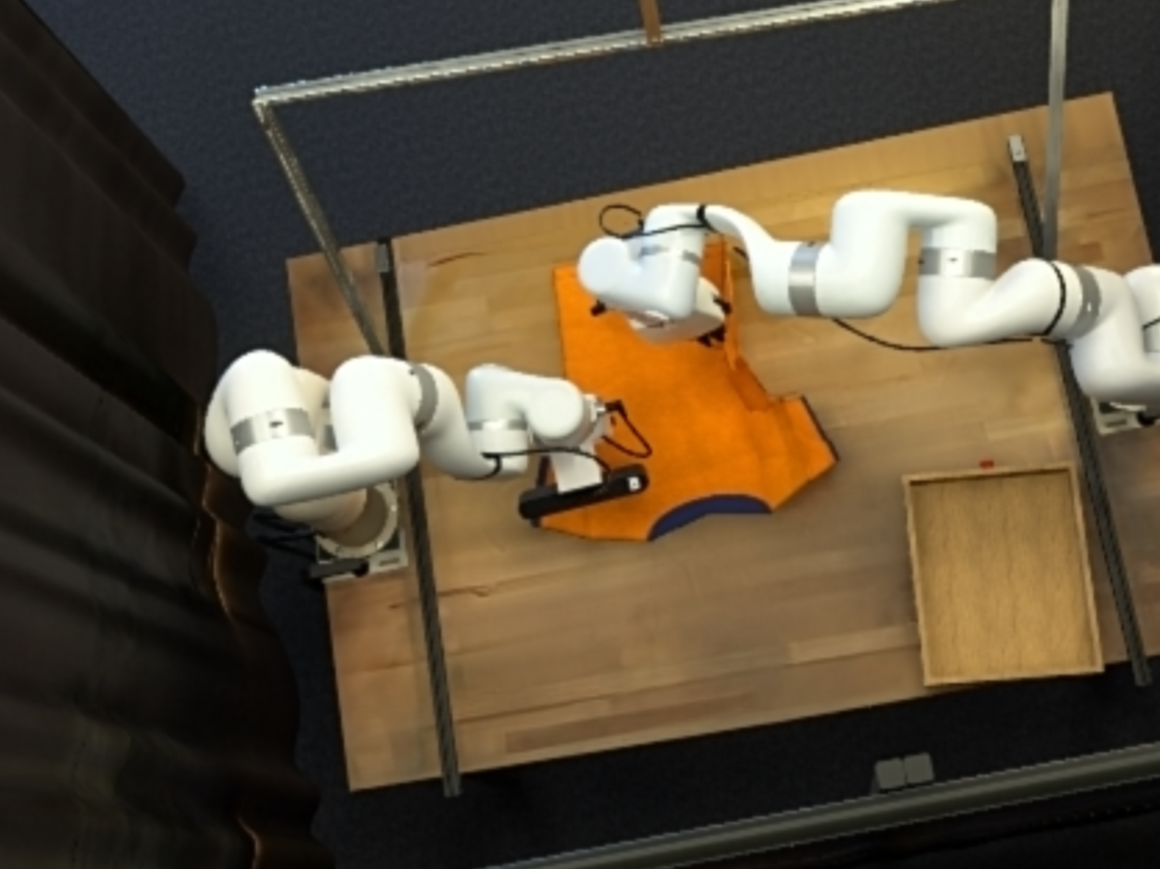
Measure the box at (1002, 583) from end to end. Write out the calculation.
Actual size: about 29.0 cm
Edge pixels: (989, 461), (1013, 680)
Size in pixels = sqrt((1013 - 989)^2 + (680 - 461)^2) = 220 px
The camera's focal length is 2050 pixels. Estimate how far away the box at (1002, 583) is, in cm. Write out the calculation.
Distance from the camera = focal length * actual size / size in pixels = 2050 * 29.0 / 220 = 270.2 cm
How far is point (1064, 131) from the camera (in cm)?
290.7
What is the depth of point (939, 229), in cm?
239.2
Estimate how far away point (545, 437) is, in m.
2.529
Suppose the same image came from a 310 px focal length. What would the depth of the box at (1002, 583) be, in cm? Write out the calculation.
Distance from the camera = focal length * actual size / size in pixels = 310 * 29.0 / 220 = 40.9 cm
